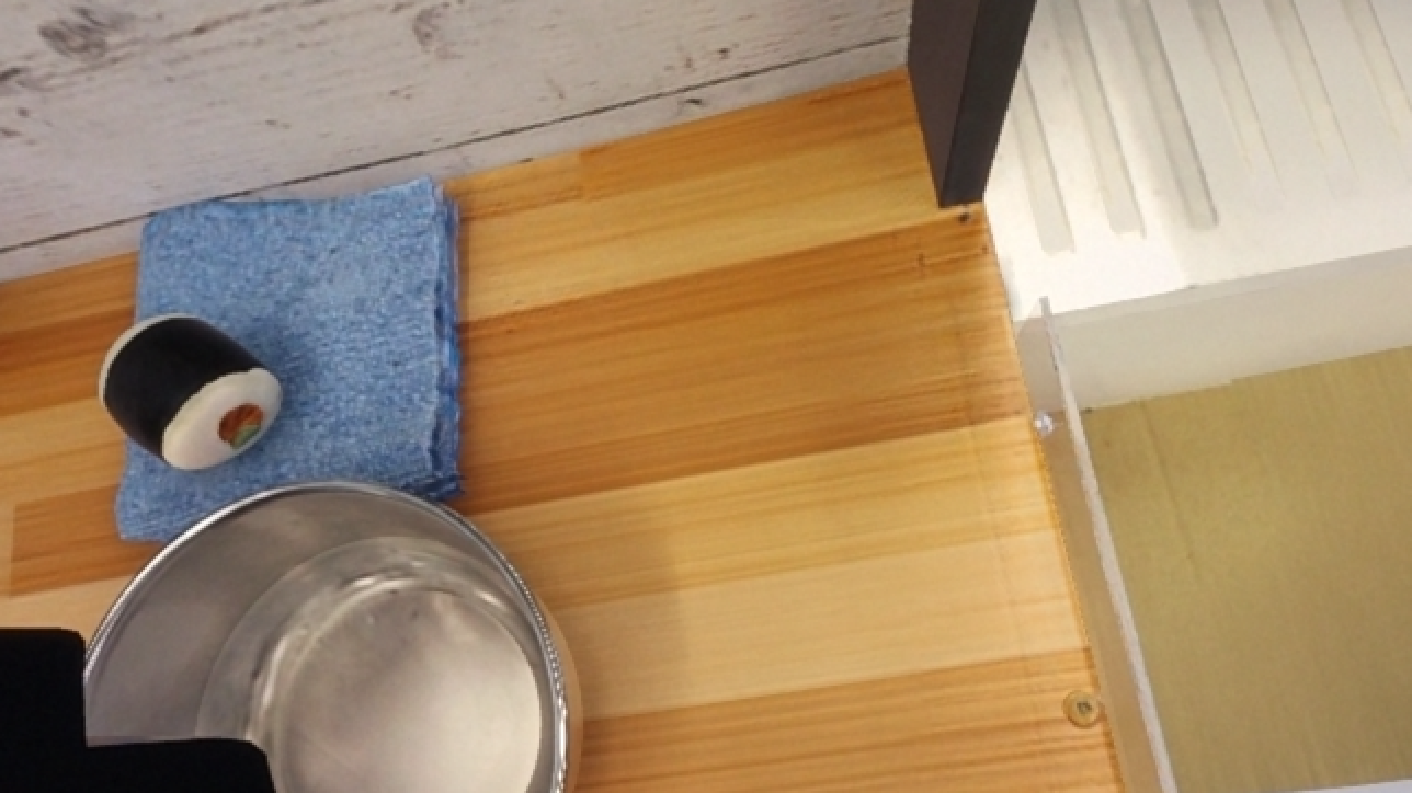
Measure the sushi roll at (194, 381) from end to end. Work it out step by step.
Real size ≈ 3.5 cm
Edges: (135, 442), (236, 340)
Size in the image = √((236 − 135)² + (442 − 340)²) = 144 px
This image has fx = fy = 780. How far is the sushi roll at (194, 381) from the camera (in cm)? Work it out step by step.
Depth = focal length × real size / size in the image = 780 × 3.5 / 144 = 19.0 cm
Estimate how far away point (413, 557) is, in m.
0.21
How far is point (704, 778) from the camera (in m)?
0.20
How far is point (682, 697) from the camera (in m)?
0.20
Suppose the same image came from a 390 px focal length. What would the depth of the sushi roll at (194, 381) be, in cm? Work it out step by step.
Depth = focal length × real size / size in the image = 390 × 3.5 / 144 = 9.5 cm
